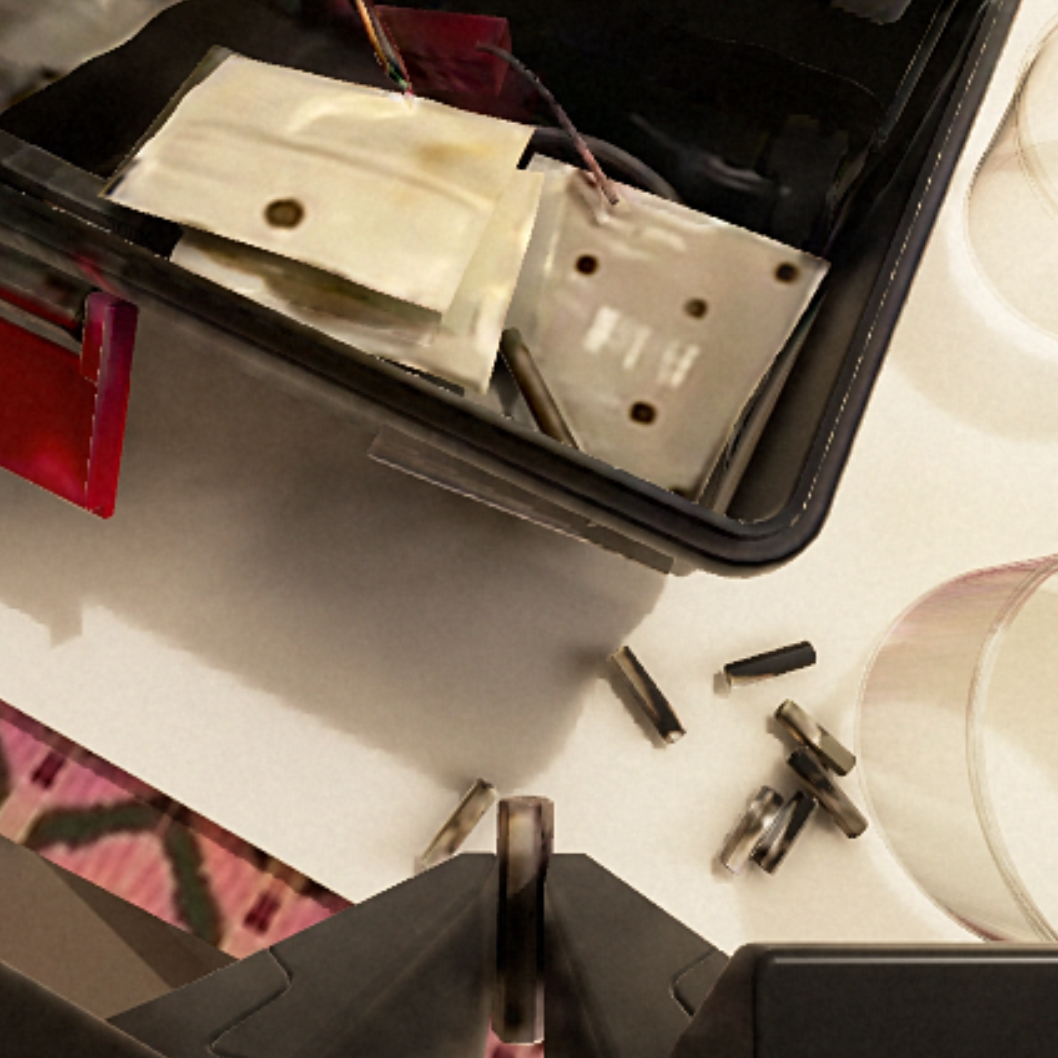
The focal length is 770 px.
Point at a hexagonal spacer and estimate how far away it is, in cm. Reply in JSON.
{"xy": [789, 719], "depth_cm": 18.9}
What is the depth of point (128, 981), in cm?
78.8
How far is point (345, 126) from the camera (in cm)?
16.7
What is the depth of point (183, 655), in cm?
19.9
